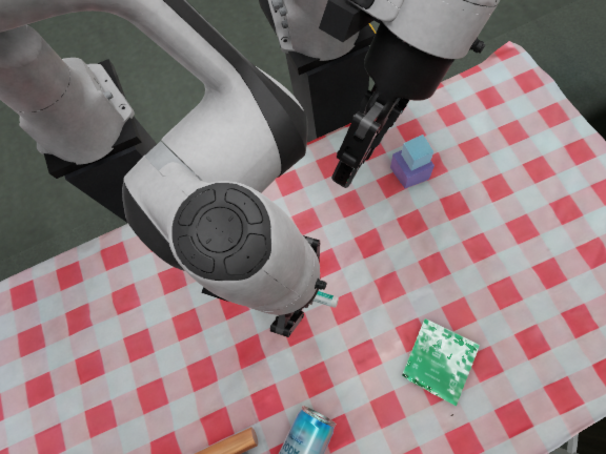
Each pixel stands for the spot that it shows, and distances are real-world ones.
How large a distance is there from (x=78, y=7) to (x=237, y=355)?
52.3 cm

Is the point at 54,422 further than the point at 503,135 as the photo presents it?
No

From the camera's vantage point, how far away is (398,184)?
0.737 m

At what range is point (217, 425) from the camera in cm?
64.7

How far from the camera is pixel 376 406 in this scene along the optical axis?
63.0 cm

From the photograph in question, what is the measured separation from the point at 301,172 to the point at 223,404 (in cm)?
40.1

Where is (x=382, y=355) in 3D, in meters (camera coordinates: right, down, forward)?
(0.122, 0.198, 0.654)

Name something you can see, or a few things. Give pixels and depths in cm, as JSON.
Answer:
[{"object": "light blue cube", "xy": [421, 153], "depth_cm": 66.3}, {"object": "green flat packet", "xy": [455, 353], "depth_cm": 63.2}]

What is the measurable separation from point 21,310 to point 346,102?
2.472ft

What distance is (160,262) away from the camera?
74.1cm

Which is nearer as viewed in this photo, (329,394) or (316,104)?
(329,394)

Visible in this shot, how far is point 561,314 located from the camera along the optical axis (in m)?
0.643

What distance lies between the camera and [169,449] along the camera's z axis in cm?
64.1

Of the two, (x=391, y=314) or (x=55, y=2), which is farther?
(x=391, y=314)

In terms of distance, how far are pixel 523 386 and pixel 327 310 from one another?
1.017ft

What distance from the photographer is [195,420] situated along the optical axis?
646 millimetres

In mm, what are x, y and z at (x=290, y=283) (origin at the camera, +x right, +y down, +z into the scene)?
(-10, 46, 350)

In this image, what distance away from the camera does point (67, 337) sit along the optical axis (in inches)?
28.08
